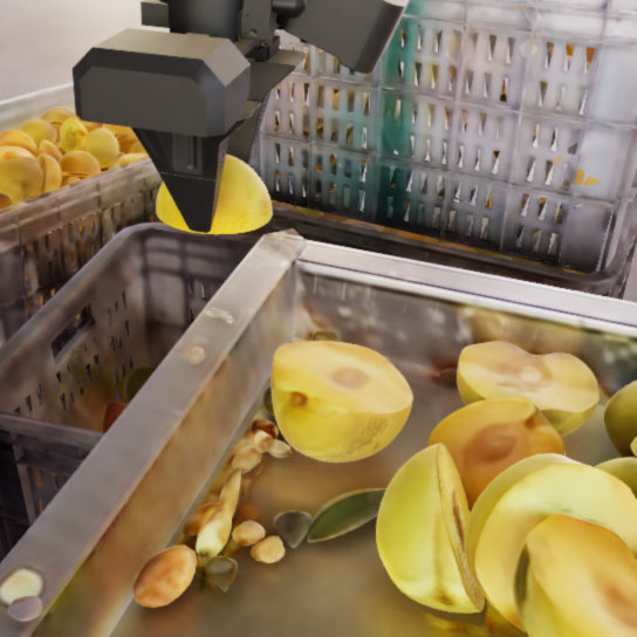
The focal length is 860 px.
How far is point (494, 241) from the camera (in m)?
0.886
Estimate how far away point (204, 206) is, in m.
0.405
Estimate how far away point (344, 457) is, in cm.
38.3
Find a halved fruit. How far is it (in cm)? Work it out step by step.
Pixel: (343, 389)
Opposite edges: (271, 401), (411, 401)
Size in pixels = 411 − 271 = 140 px
Physical size ≈ 6.4 cm
Distance = focal length × physical size ÷ size in pixels = 860 × 6.4 ÷ 140 = 39.3 cm
